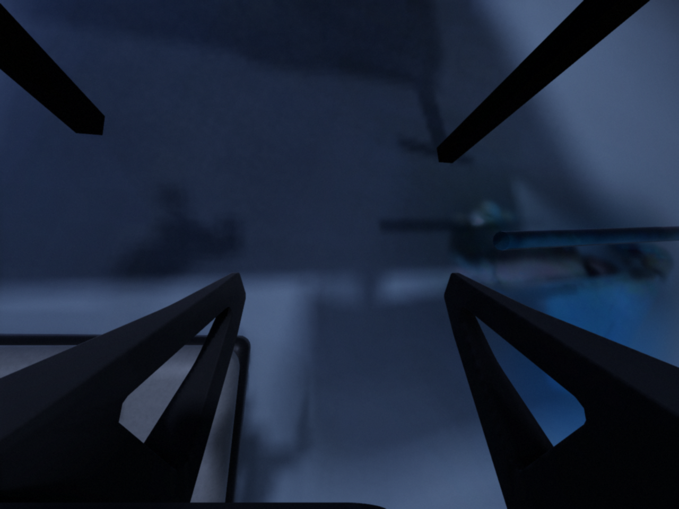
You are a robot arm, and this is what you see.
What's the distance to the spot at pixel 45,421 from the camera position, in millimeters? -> 38mm
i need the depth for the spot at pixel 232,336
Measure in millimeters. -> 97mm
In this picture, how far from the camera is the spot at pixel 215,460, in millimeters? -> 351mm
